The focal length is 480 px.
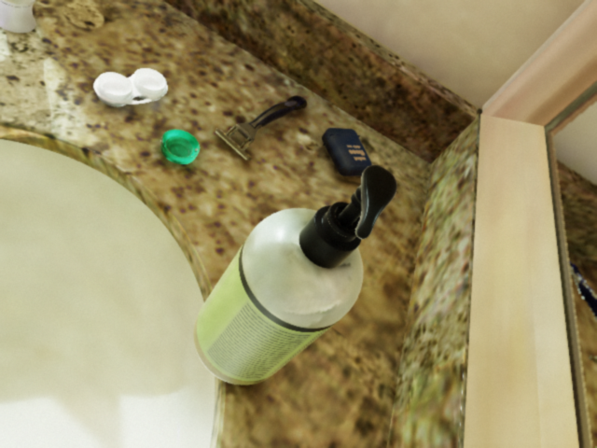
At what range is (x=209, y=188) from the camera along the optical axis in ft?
1.309

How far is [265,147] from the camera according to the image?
455 mm

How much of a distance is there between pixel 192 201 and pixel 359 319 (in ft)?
0.539

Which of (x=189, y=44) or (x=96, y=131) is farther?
(x=189, y=44)

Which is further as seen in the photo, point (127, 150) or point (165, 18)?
point (165, 18)

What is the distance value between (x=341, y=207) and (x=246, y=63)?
1.111ft

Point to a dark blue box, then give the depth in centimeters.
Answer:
[350,162], 46.8 centimeters

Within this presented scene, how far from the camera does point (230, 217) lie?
0.392 metres

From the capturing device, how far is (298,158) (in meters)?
0.467

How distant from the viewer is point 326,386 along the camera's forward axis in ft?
1.133

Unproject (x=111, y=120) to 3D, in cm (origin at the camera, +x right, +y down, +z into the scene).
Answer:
(-15.2, -8.4, 39.4)

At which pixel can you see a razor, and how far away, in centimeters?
(251, 126), 43.4 centimeters

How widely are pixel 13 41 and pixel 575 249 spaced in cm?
44.5

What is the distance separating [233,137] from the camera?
17.48 inches

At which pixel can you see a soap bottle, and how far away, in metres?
(250, 333), 0.257 metres

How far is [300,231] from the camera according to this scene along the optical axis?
9.43 inches

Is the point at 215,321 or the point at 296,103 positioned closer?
the point at 215,321

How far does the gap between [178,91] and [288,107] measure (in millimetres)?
105

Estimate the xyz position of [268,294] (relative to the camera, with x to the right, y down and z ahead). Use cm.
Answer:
(-1.5, 3.4, 23.2)

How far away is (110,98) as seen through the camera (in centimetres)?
39.3
